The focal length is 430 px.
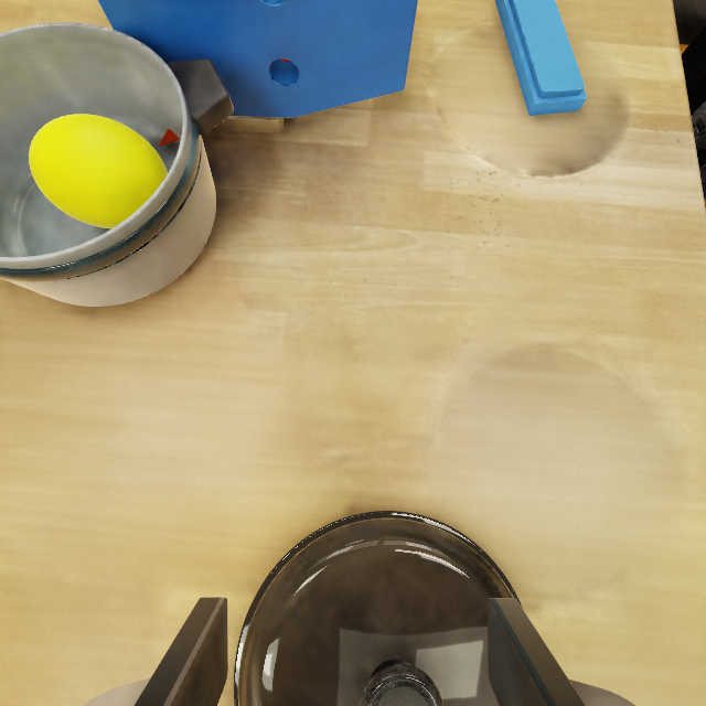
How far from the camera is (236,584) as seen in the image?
0.19m

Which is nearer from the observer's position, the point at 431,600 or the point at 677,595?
the point at 431,600

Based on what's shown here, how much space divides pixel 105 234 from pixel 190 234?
0.05 m

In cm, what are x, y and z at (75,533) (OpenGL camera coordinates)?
(-12.7, -8.3, -19.6)

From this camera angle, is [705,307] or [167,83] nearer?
[167,83]

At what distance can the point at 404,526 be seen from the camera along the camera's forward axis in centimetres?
18.0

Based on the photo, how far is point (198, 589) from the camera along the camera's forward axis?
0.19 m

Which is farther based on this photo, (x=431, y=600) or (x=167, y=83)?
(x=167, y=83)

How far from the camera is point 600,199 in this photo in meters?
0.25

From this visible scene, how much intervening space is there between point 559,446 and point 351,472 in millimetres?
103

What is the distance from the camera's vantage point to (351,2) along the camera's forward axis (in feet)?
0.60

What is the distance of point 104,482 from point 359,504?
0.396 ft

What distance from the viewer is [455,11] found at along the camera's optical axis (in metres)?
0.28

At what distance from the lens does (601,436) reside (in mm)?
211

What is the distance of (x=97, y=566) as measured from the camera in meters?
0.19

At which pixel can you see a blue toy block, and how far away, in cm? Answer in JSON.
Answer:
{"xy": [546, 51], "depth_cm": 25.7}

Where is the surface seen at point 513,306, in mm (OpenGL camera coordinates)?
(86, 25, -229)

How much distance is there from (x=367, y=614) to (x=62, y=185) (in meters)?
0.23
